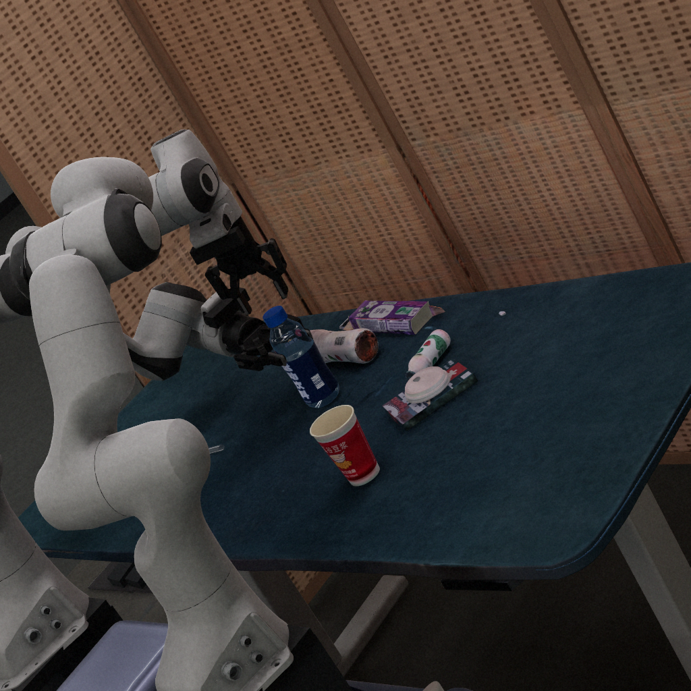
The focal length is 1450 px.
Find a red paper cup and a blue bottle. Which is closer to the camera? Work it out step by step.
Red paper cup: pixel (341, 430), depth: about 225.0 cm
Blue bottle: pixel (320, 377), depth: about 258.5 cm
Comparison: 225.0 < 258.5
Answer: red paper cup
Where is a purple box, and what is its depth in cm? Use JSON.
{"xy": [394, 318], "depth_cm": 270.5}
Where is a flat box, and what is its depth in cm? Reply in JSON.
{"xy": [403, 407], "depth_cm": 241.8}
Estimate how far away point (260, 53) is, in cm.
309.9
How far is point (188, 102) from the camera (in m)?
3.299
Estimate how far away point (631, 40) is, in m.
2.564
